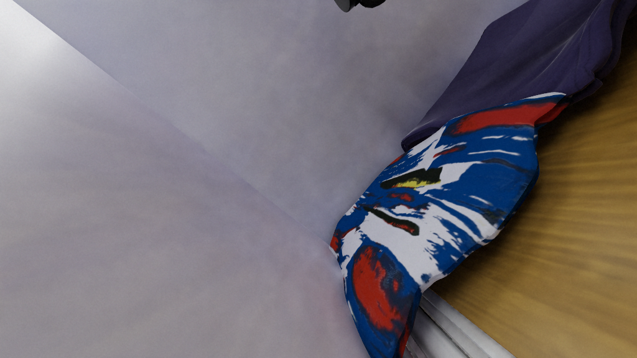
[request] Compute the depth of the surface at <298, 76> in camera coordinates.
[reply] About 16.2 inches
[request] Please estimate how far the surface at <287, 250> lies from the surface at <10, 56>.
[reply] About 12.3 inches
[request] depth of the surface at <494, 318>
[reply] About 4.3 inches
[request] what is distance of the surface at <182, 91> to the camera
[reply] About 15.3 inches
